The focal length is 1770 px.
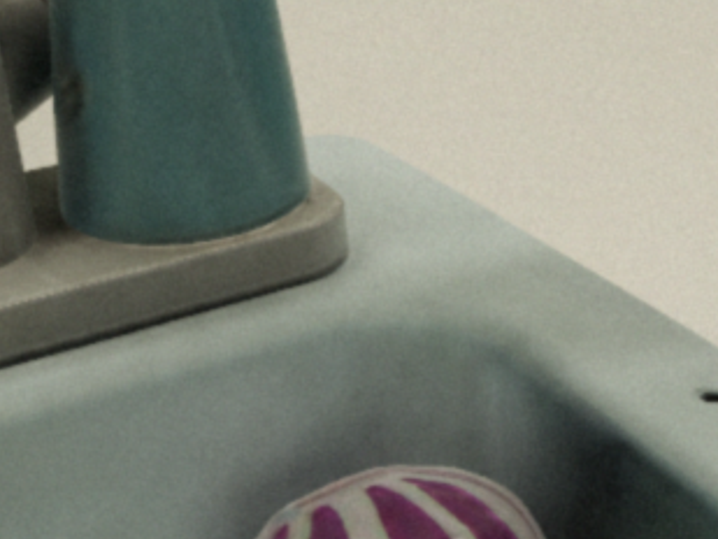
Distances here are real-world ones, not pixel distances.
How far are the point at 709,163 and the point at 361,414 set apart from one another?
0.34m

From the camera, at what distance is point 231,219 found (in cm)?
28.2

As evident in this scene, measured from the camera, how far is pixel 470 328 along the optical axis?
0.27 m

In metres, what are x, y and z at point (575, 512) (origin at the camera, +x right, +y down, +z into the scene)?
(0.032, 0.036, 0.258)

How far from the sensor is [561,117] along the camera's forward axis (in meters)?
0.65

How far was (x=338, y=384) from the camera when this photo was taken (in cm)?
28.4

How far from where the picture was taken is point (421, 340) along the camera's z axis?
28.0 centimetres

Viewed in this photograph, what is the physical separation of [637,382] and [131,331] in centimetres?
8.0

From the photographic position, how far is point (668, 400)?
0.25 m

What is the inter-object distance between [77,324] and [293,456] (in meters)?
0.04

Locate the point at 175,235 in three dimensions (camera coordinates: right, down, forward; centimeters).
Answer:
(-2.9, -0.5, 28.1)

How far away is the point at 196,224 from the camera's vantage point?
280mm

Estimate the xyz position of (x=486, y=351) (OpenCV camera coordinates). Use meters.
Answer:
(0.020, 0.013, 0.272)

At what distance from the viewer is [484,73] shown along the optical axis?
697 mm

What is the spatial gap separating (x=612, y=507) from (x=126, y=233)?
89 mm

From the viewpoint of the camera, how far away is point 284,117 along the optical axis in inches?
11.27

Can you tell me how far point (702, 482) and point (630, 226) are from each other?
0.33 m
